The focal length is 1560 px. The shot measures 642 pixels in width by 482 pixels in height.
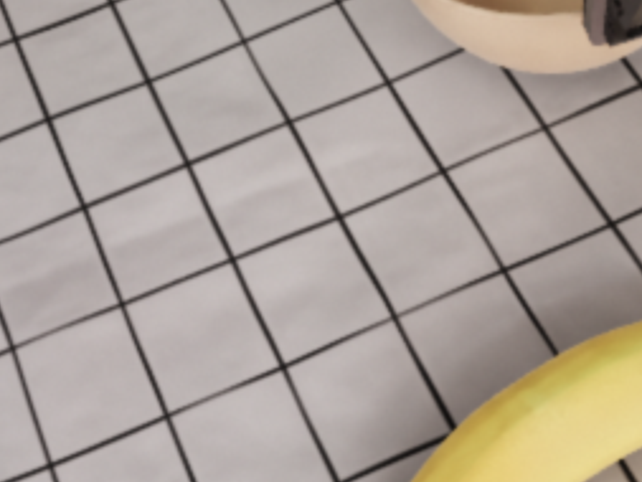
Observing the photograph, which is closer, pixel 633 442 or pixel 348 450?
pixel 633 442

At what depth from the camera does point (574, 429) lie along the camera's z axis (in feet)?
1.41

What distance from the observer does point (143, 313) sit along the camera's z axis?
52.0 centimetres

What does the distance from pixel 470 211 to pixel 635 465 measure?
0.361 feet

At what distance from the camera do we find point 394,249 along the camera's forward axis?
0.52 metres

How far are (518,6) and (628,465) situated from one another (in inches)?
7.47

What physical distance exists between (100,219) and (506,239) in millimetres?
142

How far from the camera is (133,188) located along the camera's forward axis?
1.817 ft

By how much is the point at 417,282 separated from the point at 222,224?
0.07 meters

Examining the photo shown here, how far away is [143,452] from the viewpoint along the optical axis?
0.49m

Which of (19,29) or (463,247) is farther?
(19,29)

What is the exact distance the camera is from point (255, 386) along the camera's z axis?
1.624ft

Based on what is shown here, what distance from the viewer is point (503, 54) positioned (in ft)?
1.68

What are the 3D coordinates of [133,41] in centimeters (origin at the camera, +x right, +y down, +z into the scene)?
(-7.1, -7.6, 60.1)

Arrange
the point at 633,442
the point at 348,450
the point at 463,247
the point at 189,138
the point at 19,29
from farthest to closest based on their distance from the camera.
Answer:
the point at 19,29
the point at 189,138
the point at 463,247
the point at 348,450
the point at 633,442

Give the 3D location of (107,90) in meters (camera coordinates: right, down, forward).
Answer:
(-0.079, -0.056, 0.587)

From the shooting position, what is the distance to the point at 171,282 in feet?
1.72

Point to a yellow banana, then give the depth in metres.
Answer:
[493,478], 0.425 metres
